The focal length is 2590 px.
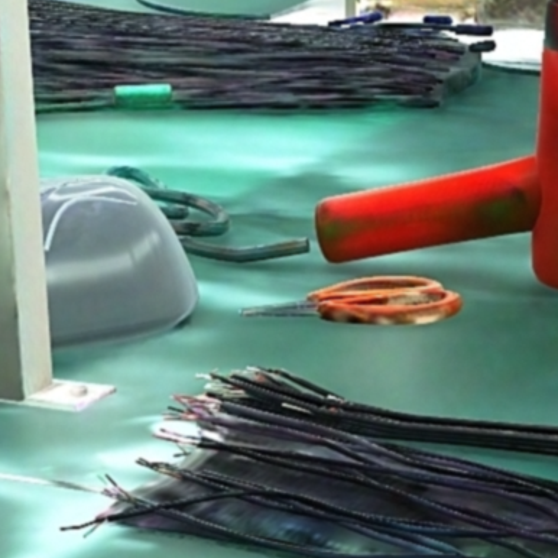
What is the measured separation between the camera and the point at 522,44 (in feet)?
7.164

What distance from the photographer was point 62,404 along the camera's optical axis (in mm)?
1141

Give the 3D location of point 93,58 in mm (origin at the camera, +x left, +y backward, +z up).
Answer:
(140, -1948, 166)

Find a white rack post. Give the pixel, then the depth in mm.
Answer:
(5, 200), 1125 mm

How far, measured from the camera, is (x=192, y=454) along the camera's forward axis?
1.018m

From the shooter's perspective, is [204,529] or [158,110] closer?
[204,529]

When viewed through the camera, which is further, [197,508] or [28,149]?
[28,149]

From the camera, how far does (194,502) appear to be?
0.983 metres

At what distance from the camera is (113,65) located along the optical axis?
1.938 m

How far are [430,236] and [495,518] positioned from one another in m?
0.451

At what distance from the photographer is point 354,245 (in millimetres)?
1380

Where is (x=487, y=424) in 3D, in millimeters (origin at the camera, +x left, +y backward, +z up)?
(-86, -1072, -60)

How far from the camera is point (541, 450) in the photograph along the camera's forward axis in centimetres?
106.2

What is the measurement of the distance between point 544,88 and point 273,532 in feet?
1.461

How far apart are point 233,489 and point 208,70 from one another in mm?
973

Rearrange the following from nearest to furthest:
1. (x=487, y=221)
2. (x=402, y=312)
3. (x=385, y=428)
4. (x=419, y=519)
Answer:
(x=419, y=519), (x=385, y=428), (x=402, y=312), (x=487, y=221)

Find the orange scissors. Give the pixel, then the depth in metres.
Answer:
(382, 304), 1.299 metres

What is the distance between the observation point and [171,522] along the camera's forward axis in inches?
38.50

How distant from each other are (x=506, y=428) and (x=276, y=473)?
120mm
